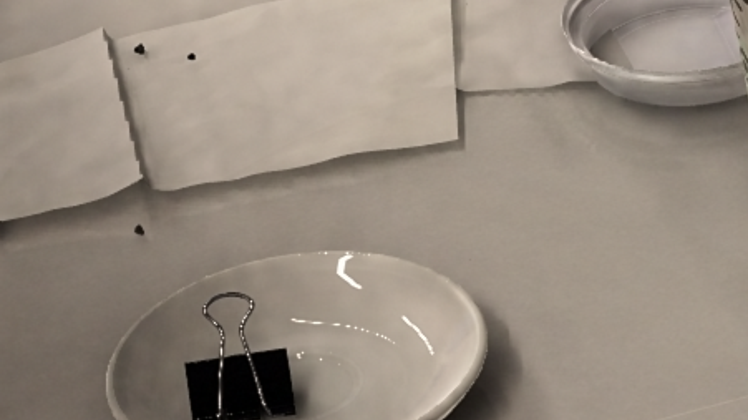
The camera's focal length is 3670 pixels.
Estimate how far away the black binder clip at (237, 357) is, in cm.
114.0
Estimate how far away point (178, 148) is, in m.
1.310
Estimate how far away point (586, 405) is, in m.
1.154
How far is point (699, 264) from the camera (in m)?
1.221
